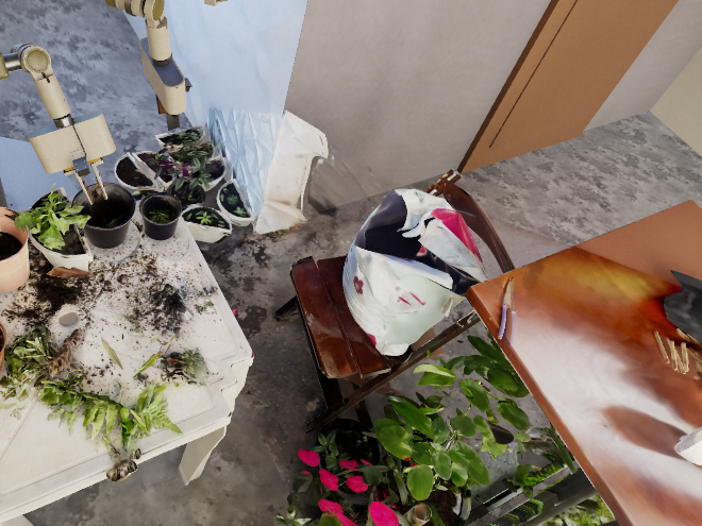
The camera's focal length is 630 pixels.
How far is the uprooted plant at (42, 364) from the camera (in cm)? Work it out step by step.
Real size ≈ 11.7 cm
Opposite edges: (5, 358), (64, 369)
Apparent size = √((64 − 5)² + (369 − 358)²) = 60 px
Distance = focal length × real size ÷ apparent size = 630 × 11.7 ÷ 60 = 122.8 cm
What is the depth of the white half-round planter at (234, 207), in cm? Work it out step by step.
Real size ≈ 19.1 cm
Opposite edges: (223, 184), (244, 226)
Apparent size = √((244 − 223)² + (226 − 184)²) = 47 px
Distance = focal length × real size ÷ apparent size = 630 × 19.1 ÷ 47 = 256.0 cm
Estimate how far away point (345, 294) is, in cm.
186.2
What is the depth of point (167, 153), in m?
2.57
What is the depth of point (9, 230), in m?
1.42
